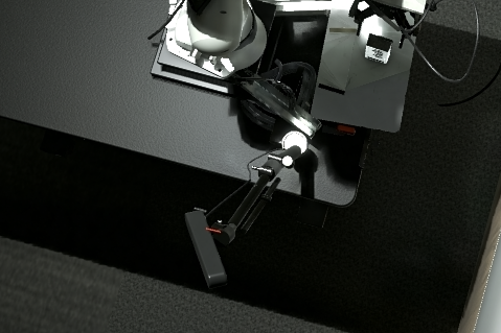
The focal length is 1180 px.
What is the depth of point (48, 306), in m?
3.53
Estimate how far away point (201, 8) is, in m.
2.23
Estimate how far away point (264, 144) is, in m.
2.67
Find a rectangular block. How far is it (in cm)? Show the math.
Position in the image: (374, 50)
Edges: (366, 44), (391, 52)
Apparent span = sqrt((391 - 366)^2 + (52 - 44)^2) = 26 px
Actual span ≈ 5.5 cm
Depth = focal length * actual span / apparent span = 1180 * 5.5 / 26 = 249.6 cm
